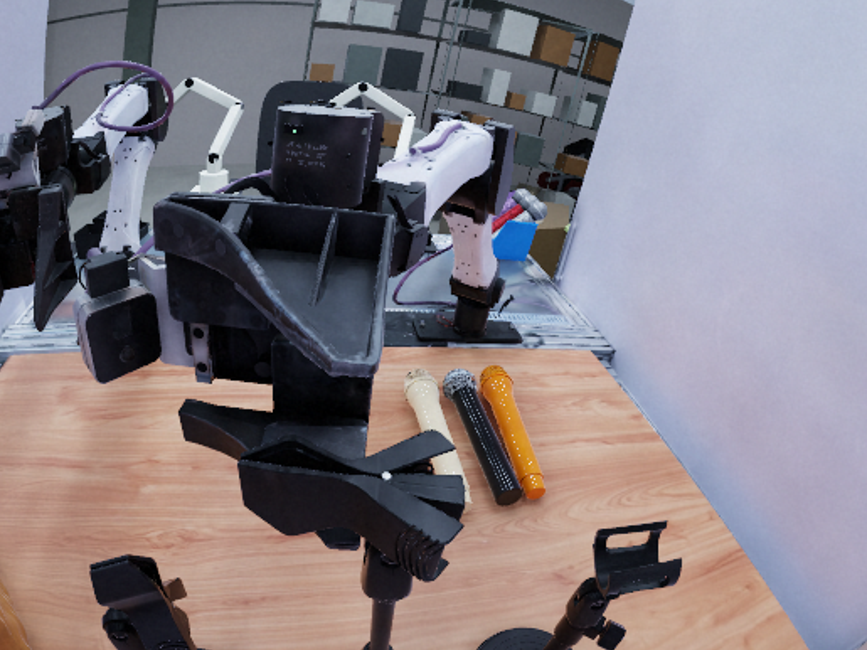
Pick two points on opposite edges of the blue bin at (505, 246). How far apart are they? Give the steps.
Real size ≈ 10.8 cm
Edges: (505, 259), (519, 220)
Size in the image = √((519 - 505)² + (259 - 220)²) = 41 px
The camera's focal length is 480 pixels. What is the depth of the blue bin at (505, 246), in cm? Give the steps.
Distance from the camera = focal length × real size / size in the image = 480 × 10.8 / 41 = 126.4 cm
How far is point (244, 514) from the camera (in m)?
0.474
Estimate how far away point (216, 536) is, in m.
0.442
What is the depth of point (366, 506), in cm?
15.3
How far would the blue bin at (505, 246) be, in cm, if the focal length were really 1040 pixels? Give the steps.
Distance from the camera = focal length × real size / size in the image = 1040 × 10.8 / 41 = 274.0 cm
